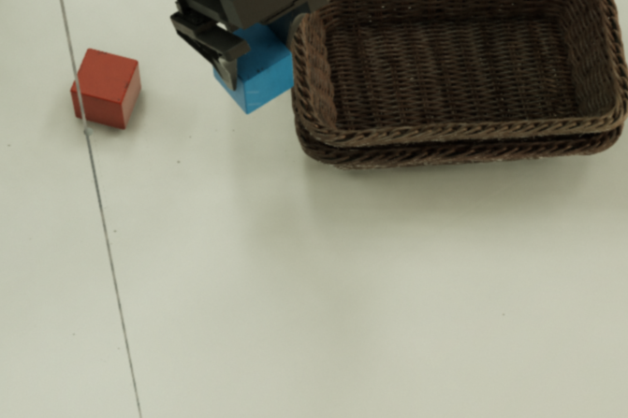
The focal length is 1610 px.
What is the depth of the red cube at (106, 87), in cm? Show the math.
Physical span ≈ 6.9 cm
Edges: (98, 123), (115, 55)
Span in the image = sqrt((115 - 98)^2 + (123 - 55)^2) = 70 px
Depth = focal length * physical span / span in the image = 1610 * 6.9 / 70 = 158.7 cm
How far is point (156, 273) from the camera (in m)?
1.456
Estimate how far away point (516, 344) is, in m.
1.418
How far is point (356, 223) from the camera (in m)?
1.480
